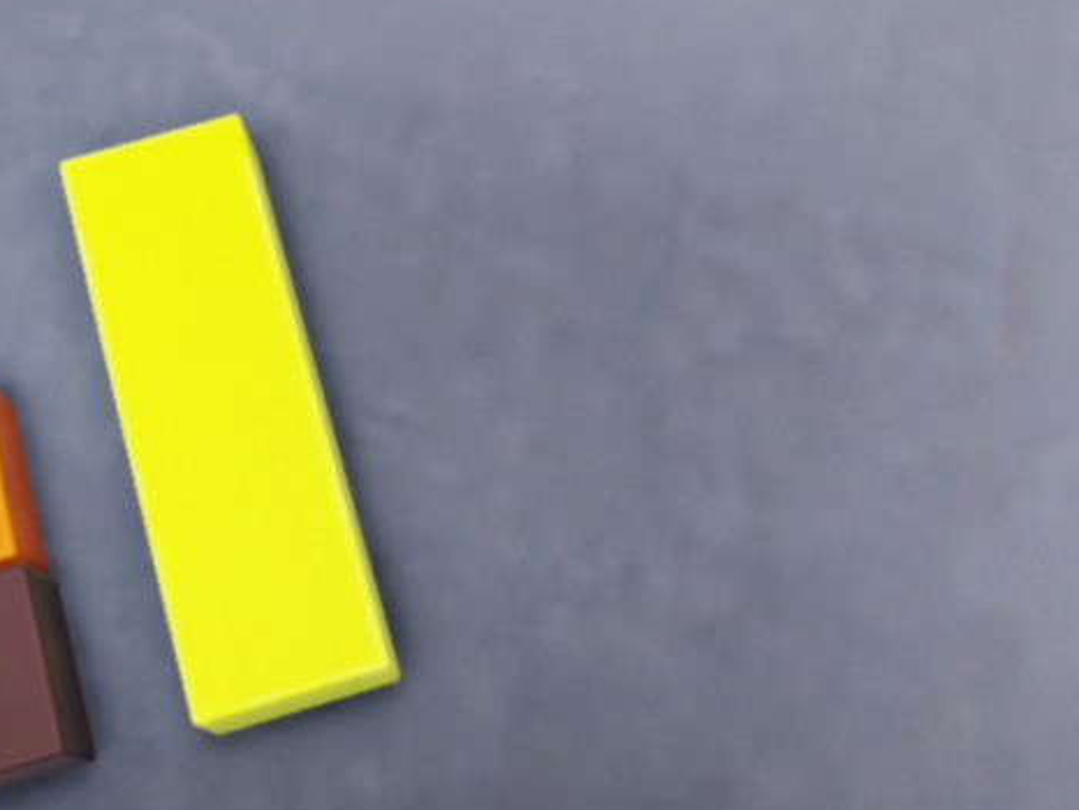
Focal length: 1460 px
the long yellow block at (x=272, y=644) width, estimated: 2.9 cm
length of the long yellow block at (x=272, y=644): 9.1 cm
